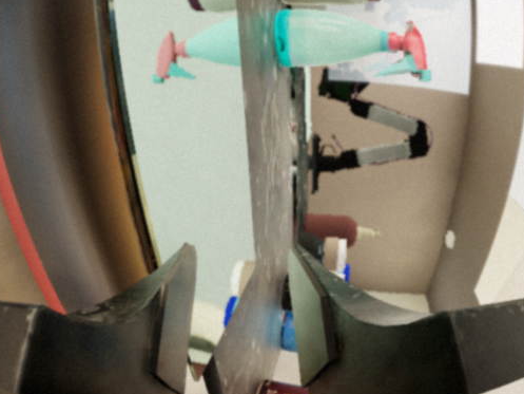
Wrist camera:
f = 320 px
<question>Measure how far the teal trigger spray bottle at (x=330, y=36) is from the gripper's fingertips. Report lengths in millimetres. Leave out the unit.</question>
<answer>335</answer>
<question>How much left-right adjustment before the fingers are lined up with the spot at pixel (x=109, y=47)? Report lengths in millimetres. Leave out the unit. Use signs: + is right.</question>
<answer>-74</answer>
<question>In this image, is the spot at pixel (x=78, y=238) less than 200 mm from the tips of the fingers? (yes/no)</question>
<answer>yes</answer>
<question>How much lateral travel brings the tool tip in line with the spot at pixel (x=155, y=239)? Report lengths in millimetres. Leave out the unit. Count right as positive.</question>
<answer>-46</answer>
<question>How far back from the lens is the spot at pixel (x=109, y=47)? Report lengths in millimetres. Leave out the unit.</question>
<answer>146</answer>
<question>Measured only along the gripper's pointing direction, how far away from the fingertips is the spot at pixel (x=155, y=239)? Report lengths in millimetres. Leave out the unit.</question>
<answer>14</answer>
